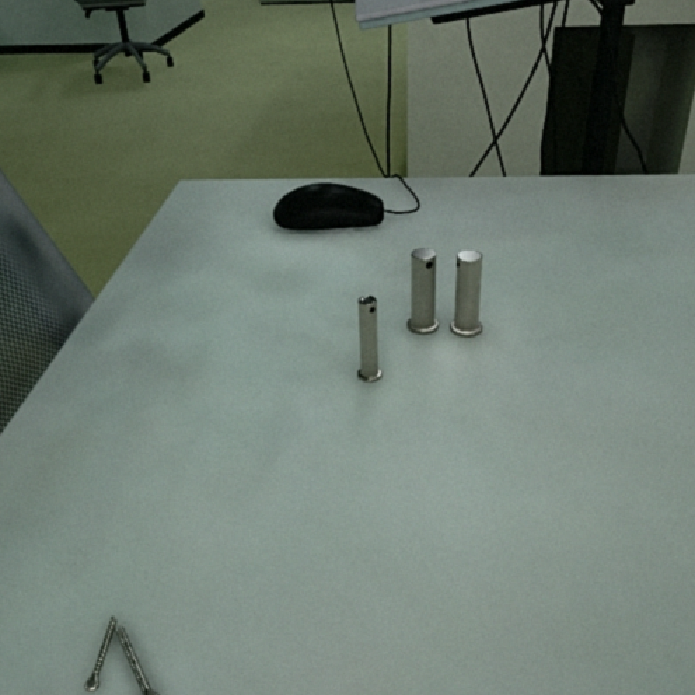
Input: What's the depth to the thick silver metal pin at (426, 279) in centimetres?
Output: 56.9
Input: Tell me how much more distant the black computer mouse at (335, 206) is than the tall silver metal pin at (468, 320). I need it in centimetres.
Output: 16.4
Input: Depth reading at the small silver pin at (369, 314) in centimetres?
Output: 51.5
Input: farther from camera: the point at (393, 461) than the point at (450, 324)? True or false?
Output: false
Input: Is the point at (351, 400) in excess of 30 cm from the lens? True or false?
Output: true
